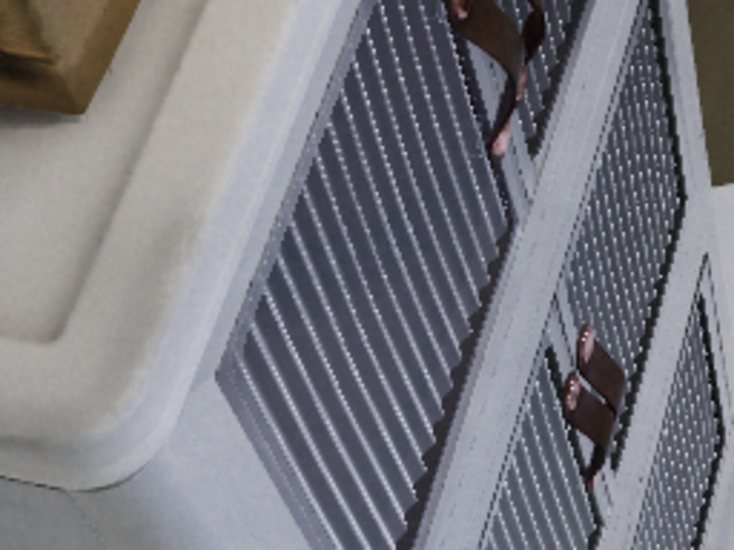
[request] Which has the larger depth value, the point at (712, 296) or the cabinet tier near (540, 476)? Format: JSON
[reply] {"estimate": "point at (712, 296)"}
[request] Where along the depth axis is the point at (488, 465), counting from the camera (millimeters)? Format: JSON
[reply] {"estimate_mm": 739}
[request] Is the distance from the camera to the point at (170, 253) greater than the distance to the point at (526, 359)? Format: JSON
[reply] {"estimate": false}
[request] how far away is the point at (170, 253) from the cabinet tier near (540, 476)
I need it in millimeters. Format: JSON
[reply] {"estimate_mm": 415}
